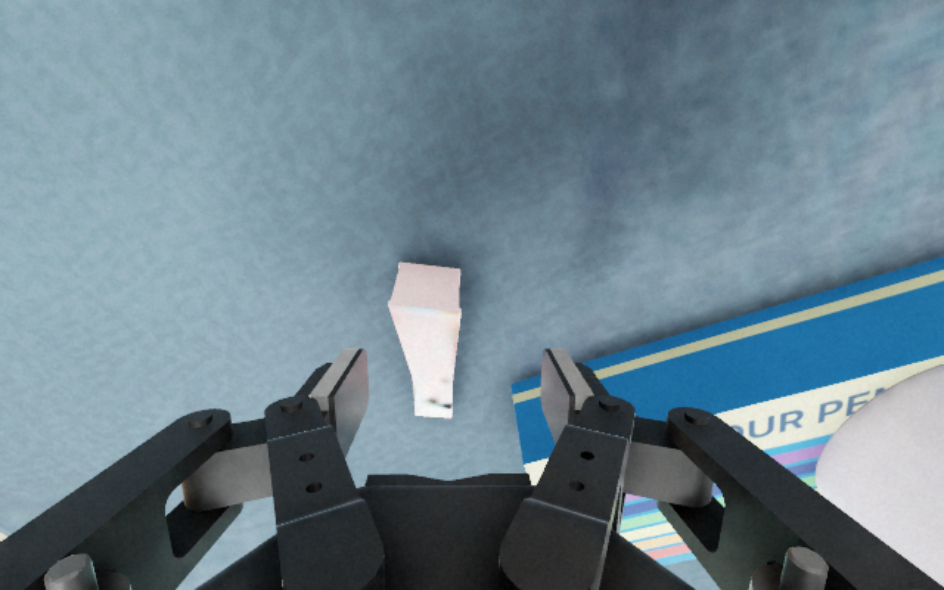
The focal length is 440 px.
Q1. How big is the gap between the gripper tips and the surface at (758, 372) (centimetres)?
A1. about 12.4 centimetres

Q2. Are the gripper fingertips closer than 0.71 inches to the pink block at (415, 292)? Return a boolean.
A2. false

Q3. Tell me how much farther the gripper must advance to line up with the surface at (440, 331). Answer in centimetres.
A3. about 2.1 centimetres

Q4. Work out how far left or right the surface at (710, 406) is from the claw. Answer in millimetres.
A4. right by 99 millimetres

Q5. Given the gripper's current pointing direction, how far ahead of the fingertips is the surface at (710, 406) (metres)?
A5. about 0.015 metres

